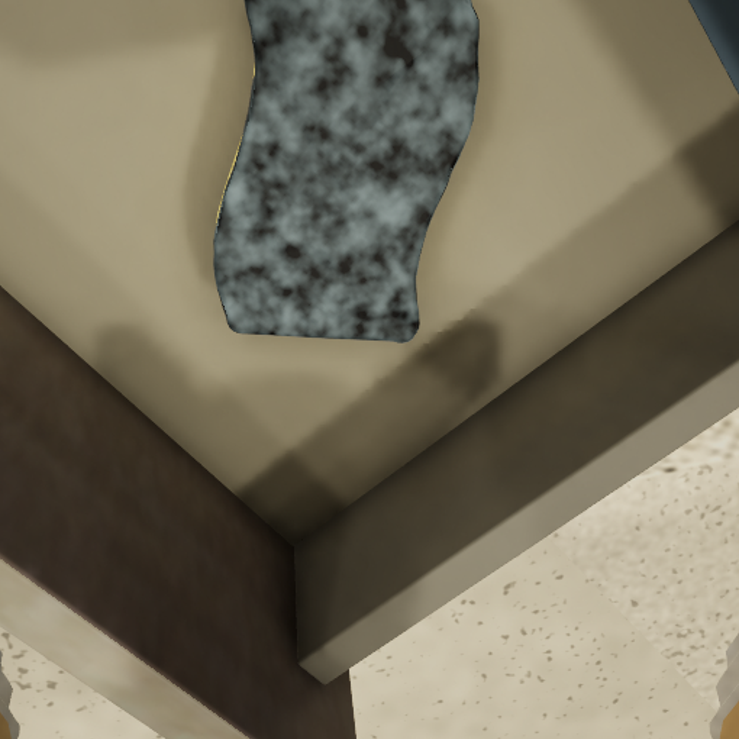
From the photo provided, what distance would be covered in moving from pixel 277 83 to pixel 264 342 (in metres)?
0.100

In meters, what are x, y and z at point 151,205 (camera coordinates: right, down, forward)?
(-0.076, -0.057, 0.282)

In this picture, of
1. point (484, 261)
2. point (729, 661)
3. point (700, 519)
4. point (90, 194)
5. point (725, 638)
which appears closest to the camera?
point (729, 661)

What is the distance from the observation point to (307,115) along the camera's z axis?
248mm

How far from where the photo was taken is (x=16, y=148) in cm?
27.0

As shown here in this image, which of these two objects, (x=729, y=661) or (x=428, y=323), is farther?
(x=428, y=323)

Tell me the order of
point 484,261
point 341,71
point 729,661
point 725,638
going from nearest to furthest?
point 729,661 → point 341,71 → point 484,261 → point 725,638

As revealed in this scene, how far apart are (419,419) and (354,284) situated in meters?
0.080

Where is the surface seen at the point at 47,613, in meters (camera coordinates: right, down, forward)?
(-0.086, 0.065, 0.209)

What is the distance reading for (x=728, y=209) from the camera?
30.5cm

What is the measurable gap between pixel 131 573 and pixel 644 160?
226 millimetres

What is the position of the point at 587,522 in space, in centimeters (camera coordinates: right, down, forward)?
(31.8, 22.4, 116.4)

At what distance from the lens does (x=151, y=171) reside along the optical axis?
277 mm

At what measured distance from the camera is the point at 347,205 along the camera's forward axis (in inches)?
10.25

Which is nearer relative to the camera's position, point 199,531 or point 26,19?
point 26,19

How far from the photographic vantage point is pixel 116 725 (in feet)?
4.073

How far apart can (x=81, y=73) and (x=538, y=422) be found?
0.646ft

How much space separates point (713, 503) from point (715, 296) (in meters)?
0.994

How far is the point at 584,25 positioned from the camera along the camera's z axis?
10.73 inches

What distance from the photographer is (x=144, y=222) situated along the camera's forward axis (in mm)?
284

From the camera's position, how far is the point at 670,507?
3.832 ft

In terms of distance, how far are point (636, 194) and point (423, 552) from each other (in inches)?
5.99

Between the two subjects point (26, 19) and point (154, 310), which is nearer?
point (26, 19)
